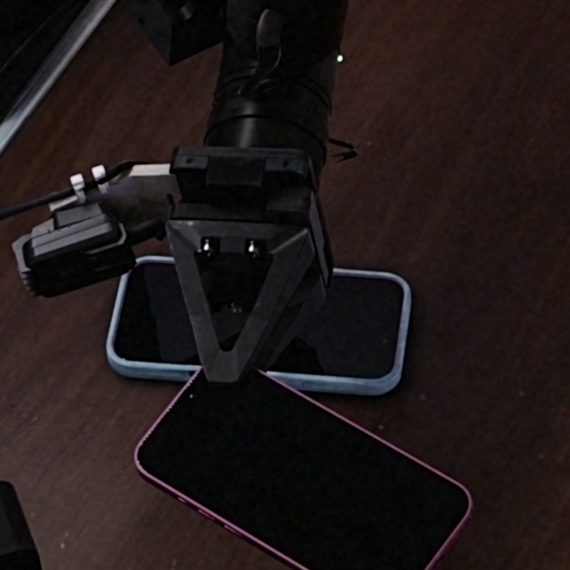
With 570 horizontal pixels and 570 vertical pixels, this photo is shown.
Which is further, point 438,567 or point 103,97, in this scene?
point 103,97

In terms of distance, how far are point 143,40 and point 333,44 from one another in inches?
12.33

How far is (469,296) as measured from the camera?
1.59 m

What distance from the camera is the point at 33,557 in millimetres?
1173

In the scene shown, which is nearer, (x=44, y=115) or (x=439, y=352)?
(x=439, y=352)

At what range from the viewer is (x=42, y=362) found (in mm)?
1575

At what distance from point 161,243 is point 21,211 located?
197 mm

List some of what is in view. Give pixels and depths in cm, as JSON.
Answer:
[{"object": "light blue phone case", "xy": [375, 384], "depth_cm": 154.1}, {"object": "pink-framed phone", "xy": [288, 464], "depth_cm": 135.8}]

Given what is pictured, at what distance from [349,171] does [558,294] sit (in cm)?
14.1

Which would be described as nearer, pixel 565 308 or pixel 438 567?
pixel 438 567

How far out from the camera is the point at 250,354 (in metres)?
1.38

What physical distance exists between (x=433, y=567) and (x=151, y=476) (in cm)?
13.5

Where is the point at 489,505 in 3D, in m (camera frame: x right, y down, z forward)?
(0.101, 0.109, 1.504)

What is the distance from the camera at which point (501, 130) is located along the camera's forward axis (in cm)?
167.1

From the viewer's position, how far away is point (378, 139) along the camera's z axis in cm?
167.0

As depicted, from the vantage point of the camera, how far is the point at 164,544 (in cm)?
149.6

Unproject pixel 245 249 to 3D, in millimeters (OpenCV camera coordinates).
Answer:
(-18, -16, 1397)

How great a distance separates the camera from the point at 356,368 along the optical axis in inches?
60.95
